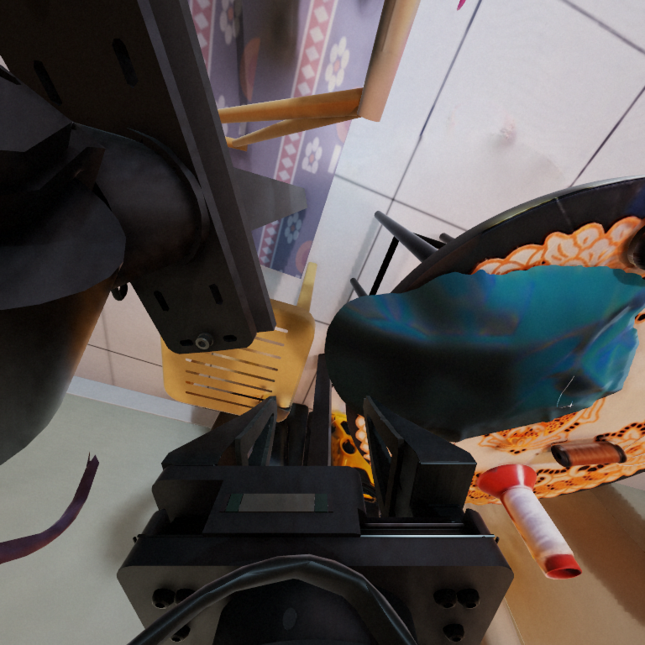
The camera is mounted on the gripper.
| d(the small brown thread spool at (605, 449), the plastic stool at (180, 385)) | 30.0 in |
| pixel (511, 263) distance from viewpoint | 7.0 in |
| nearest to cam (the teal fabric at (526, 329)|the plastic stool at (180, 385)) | the teal fabric |
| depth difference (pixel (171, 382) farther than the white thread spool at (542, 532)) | 13.2 in |
